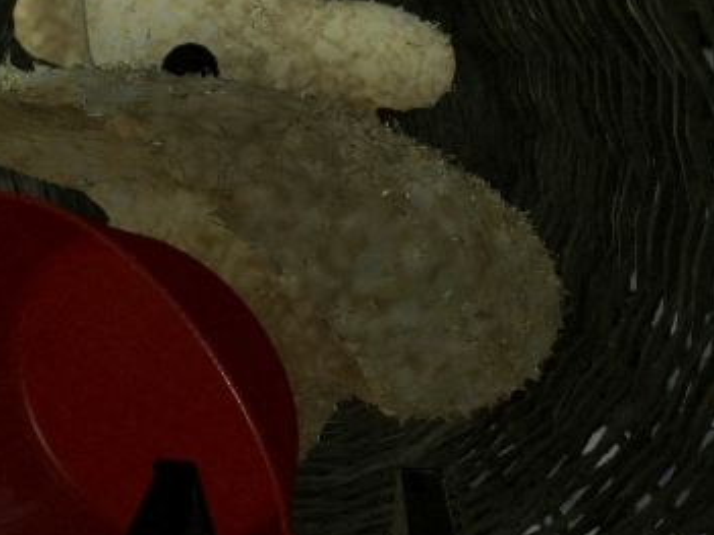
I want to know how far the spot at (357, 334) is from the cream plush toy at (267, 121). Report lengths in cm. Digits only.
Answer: 3.3
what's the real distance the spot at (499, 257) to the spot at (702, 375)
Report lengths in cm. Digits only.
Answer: 5.3
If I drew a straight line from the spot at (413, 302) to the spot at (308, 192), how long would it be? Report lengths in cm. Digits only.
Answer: 2.1
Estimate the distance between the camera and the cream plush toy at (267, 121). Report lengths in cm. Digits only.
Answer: 7.4
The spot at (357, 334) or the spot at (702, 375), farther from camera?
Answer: spot at (702, 375)
